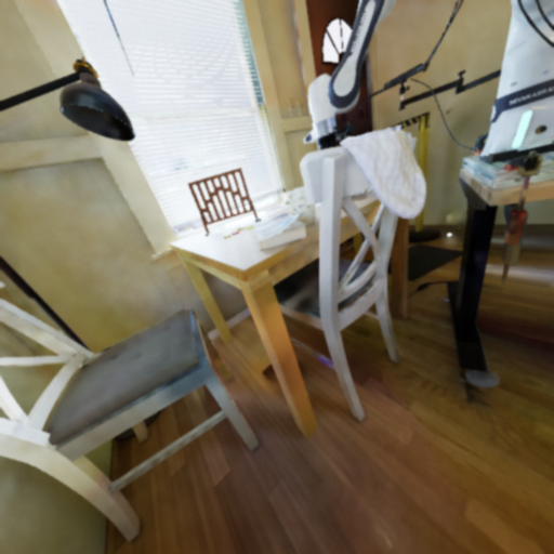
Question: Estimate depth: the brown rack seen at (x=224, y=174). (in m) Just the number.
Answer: 0.916

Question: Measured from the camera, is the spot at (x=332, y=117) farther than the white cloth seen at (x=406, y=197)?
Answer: yes

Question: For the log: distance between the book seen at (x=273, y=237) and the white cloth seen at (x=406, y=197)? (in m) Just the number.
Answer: 0.304

